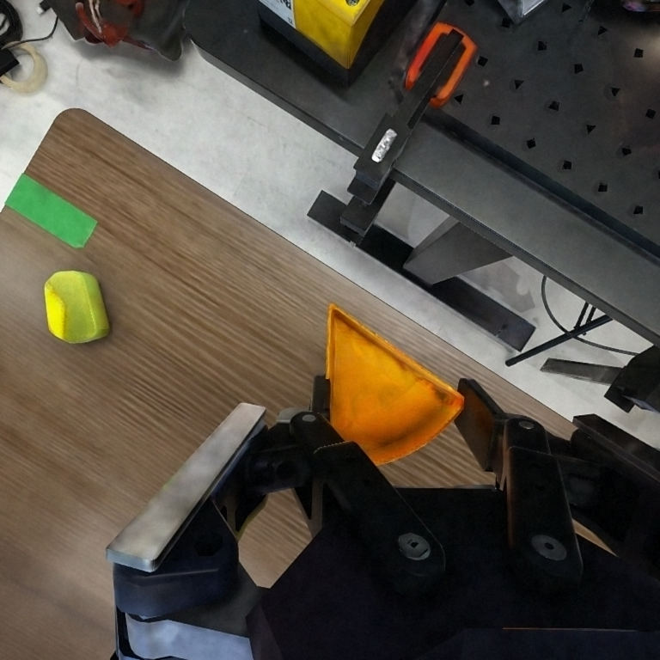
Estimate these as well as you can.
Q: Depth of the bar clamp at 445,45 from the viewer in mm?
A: 209 mm
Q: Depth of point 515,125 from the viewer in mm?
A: 228 mm
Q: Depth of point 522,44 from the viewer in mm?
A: 226 mm
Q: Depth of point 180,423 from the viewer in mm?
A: 258 mm
